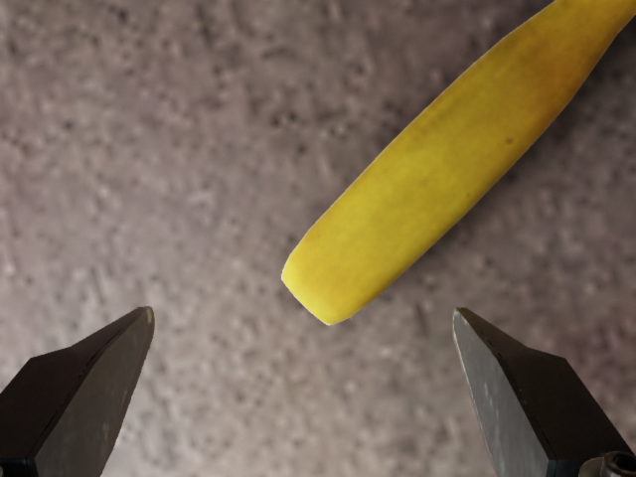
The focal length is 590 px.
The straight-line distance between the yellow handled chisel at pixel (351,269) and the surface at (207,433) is 8.9 cm.
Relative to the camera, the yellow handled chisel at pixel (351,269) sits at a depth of 17.6 cm.
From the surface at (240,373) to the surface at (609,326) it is 13.1 cm.
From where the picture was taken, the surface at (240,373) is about 21.3 cm away.
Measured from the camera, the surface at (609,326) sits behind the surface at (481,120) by 3.2 cm.
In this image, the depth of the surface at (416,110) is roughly 20.6 cm.
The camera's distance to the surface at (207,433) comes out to 21.5 cm.
